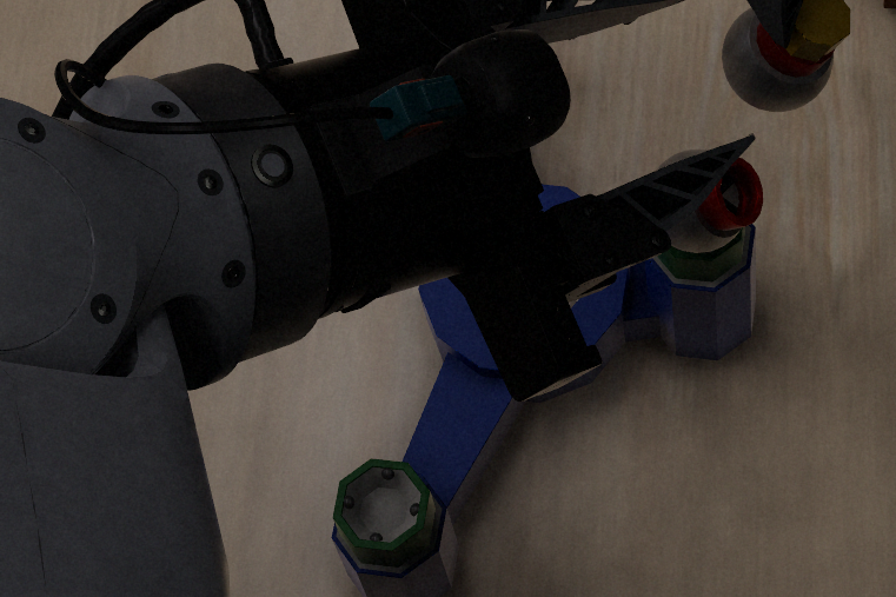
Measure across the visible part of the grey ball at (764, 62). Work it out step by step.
Real span ≈ 3.3 cm
Edge pixels: (723, 43), (821, 90)
Span in the image = √((821 - 723)² + (90 - 43)²) = 109 px
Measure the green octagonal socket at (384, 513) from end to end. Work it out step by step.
Real span ≈ 3.4 cm
Edge pixels: (353, 471), (416, 554)
Span in the image = √((416 - 353)² + (554 - 471)²) = 104 px
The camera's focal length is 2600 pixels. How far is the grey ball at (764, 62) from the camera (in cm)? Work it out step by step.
Distance = focal length · real span / span in the image = 2600 · 3.3 / 109 = 78.7 cm
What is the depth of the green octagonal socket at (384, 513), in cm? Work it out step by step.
Distance = focal length · real span / span in the image = 2600 · 3.4 / 104 = 85.0 cm
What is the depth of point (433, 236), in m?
0.683
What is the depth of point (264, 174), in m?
0.644
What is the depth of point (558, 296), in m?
0.710
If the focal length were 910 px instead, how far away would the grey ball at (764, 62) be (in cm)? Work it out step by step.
Distance = focal length · real span / span in the image = 910 · 3.3 / 109 = 27.6 cm
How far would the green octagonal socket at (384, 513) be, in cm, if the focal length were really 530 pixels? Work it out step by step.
Distance = focal length · real span / span in the image = 530 · 3.4 / 104 = 17.3 cm
